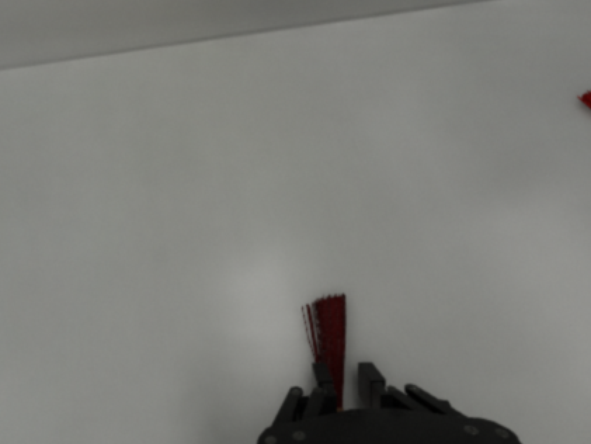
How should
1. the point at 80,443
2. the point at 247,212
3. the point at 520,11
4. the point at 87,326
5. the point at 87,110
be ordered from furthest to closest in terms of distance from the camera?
the point at 520,11 → the point at 87,110 → the point at 247,212 → the point at 87,326 → the point at 80,443

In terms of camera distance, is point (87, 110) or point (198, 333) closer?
point (198, 333)

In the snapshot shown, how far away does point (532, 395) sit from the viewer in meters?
0.200

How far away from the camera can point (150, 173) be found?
250 mm

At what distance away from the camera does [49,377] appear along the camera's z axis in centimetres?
18.2

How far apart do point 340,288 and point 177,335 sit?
0.338 ft

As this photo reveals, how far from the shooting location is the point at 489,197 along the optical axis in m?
0.262

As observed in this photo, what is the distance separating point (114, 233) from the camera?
0.226 meters

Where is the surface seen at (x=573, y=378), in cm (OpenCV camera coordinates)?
(15.9, 9.1, 20.6)

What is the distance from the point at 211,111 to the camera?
0.282m

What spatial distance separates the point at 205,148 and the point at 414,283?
17.8cm

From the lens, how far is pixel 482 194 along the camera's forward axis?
0.263 m

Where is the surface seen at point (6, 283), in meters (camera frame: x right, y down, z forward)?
(-0.180, 0.038, 0.205)

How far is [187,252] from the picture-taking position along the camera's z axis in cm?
22.4

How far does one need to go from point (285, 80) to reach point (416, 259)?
184 mm

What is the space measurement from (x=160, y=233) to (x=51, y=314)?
7.9 cm

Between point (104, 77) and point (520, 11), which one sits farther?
point (520, 11)

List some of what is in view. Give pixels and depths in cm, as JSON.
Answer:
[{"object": "red bookmark", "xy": [336, 336], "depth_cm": 20.1}]
